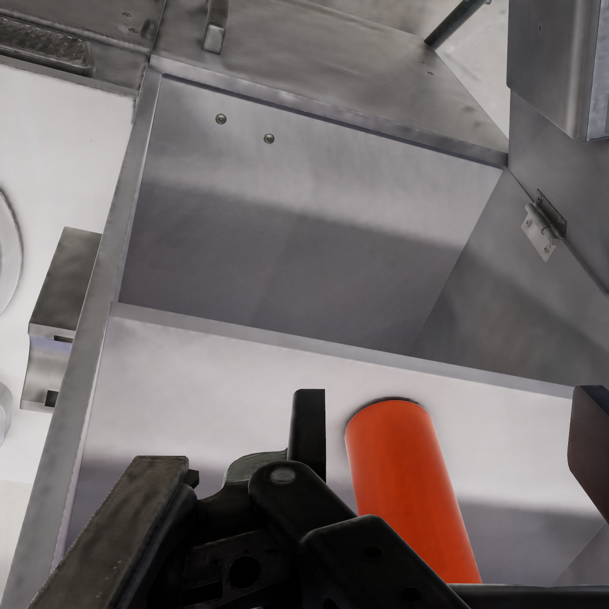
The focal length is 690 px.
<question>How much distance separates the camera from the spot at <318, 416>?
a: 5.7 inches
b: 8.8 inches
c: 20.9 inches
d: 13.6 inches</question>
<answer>a</answer>
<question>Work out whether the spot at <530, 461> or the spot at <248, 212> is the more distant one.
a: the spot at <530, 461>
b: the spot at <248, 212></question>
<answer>b</answer>
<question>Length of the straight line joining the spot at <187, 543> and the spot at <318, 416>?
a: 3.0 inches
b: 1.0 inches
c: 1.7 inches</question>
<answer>c</answer>
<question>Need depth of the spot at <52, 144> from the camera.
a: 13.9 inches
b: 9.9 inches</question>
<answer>a</answer>
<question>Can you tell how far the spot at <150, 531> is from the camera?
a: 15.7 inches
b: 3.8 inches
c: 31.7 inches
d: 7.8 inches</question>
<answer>b</answer>
